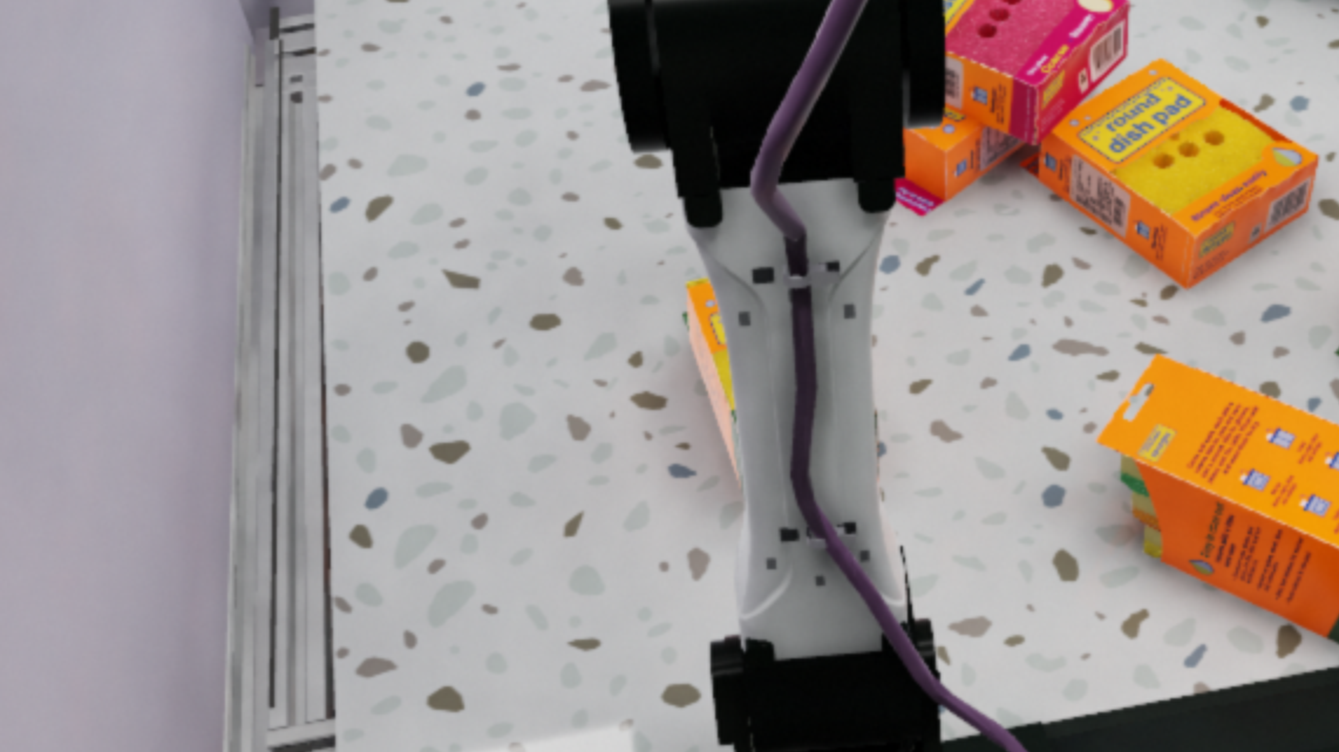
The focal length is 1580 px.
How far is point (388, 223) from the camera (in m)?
0.993
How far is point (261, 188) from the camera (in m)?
1.091
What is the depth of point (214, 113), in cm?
103.8
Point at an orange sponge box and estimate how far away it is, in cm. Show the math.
Pixel: (1220, 455)
Edge pixels: (1220, 590), (1304, 410)
Size in the image = √((1304 - 1220)² + (590 - 410)²) = 199 px
Real size ≈ 9.7 cm
Depth = focal length × real size / size in the image = 1580 × 9.7 / 199 = 77.0 cm
